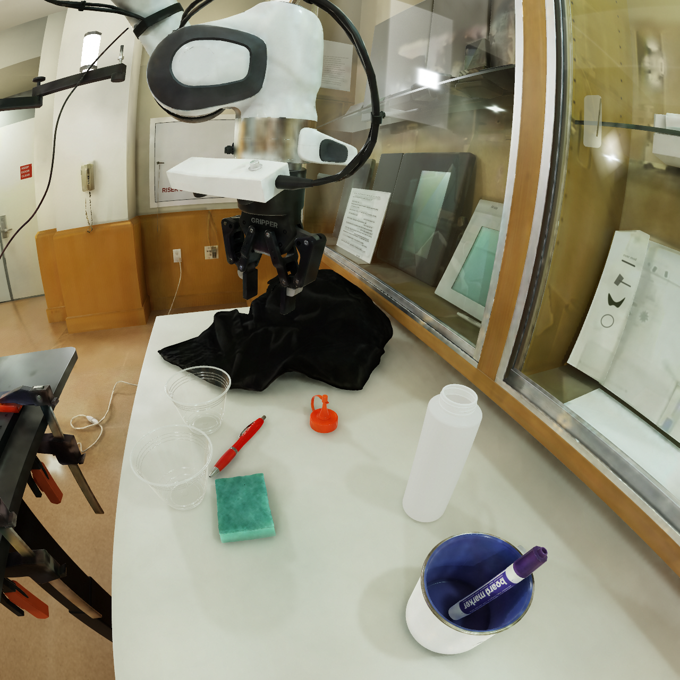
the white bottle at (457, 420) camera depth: 29 cm
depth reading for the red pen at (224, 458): 41 cm
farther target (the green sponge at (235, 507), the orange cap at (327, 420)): The orange cap
